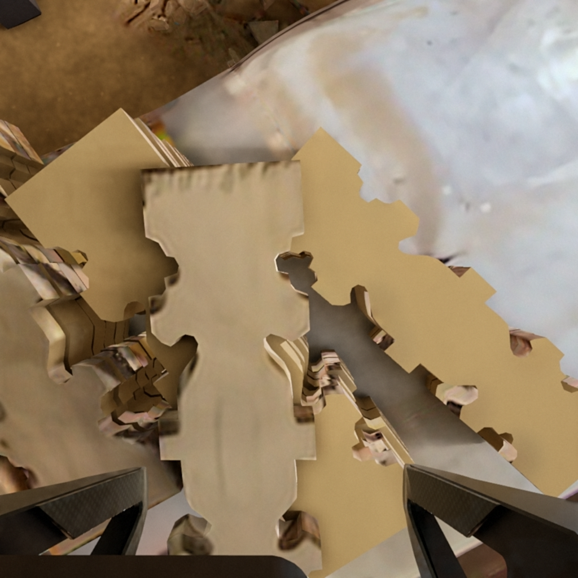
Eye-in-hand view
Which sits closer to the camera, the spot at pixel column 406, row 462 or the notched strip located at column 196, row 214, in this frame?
The notched strip located at column 196, row 214
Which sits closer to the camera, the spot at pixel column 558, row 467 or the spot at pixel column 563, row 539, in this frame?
The spot at pixel column 563, row 539
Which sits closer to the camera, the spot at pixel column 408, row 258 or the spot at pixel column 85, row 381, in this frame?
The spot at pixel column 85, row 381
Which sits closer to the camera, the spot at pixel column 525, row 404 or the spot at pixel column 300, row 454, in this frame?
The spot at pixel column 300, row 454
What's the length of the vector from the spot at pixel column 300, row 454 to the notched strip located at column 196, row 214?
4.2 inches
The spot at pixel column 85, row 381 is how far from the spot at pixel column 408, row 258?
6.5 inches
